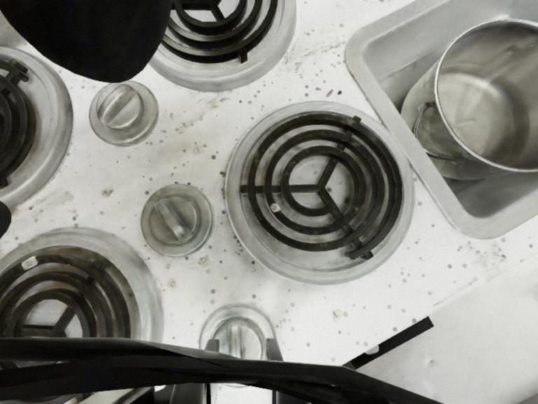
**Approach-axis distance from fingertips to the hob knob at (181, 215), please. I need it in centimetres.**
1.8cm

**How much should the hand move in the plane perpendicular to the gripper's axis to point right at the spot at (76, 215)? I need it in centimetres.**
12.6cm to the left, 8.3cm up

**How much up or down, in tool terms, separates the jaws' aim from the hob knob at (181, 215)? I need it in centimetres.**
8.2cm up

**How far in the gripper's pointing direction does the spot at (76, 215) lie beyond the fingertips? I need it in centimetres.**
3.1cm

**Please estimate the fingertips' distance from the spot at (478, 174). I need it in centimetres.**
24.4cm

**Does the hob knob at (181, 215) lie on the left-hand or right-hand side of the gripper?**
Left

